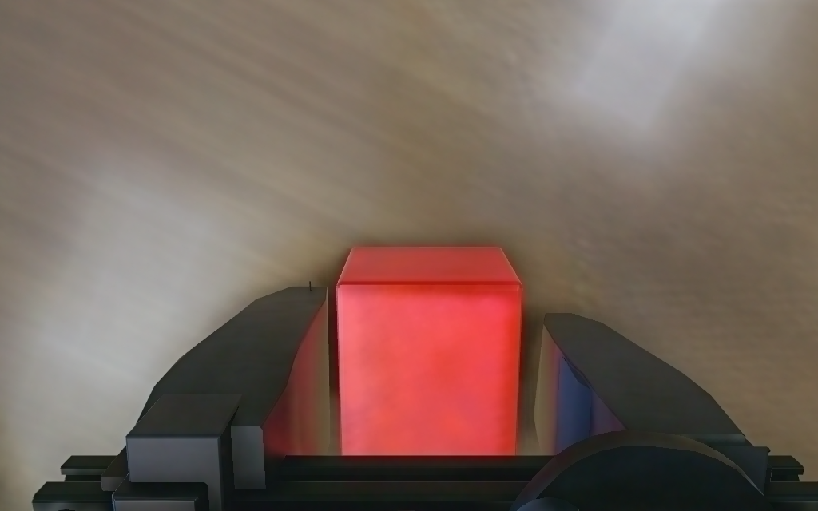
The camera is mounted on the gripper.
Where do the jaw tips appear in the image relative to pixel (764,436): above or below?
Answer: Above
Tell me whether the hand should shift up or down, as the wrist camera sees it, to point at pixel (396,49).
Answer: up
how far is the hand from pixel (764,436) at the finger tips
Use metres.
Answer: 0.074
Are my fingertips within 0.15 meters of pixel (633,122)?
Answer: Yes
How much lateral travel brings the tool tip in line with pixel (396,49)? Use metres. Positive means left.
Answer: +0.007
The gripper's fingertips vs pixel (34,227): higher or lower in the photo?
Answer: Lower
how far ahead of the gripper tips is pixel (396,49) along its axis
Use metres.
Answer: 0.009
